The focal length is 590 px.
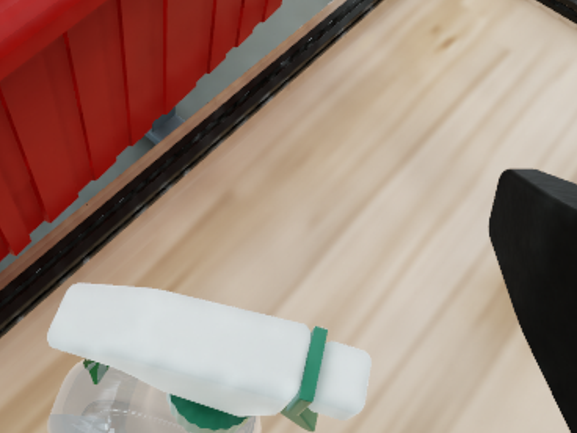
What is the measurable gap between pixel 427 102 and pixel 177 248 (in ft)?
0.913

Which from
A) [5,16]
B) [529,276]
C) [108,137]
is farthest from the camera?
[108,137]

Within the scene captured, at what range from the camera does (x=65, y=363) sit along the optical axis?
15.83 inches

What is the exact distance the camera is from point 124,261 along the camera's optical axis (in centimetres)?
44.4

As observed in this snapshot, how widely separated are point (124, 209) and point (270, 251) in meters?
0.118

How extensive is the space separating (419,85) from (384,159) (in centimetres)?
9.9

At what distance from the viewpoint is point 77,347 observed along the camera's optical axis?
0.161 metres

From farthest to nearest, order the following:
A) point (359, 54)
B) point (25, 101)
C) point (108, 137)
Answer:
point (359, 54), point (108, 137), point (25, 101)

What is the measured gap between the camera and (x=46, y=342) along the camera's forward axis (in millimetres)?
406

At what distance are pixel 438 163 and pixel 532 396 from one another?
199 millimetres

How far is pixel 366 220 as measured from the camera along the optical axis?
1.632ft

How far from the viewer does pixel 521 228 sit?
0.252 feet

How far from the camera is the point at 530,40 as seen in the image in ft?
2.078

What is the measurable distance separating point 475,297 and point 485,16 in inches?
12.73

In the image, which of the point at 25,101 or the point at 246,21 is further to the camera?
the point at 246,21

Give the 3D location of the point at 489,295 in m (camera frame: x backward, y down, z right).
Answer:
(-0.485, 0.061, 0.156)

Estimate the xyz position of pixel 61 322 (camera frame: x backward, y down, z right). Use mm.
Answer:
(-166, 30, -65)

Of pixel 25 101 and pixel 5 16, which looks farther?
pixel 25 101

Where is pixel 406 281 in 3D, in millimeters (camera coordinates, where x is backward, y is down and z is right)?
(-478, 50, 91)

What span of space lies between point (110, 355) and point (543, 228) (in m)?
0.121

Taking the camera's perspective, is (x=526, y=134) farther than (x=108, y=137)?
Yes

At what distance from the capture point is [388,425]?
16.71 inches

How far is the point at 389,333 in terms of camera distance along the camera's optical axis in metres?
0.456
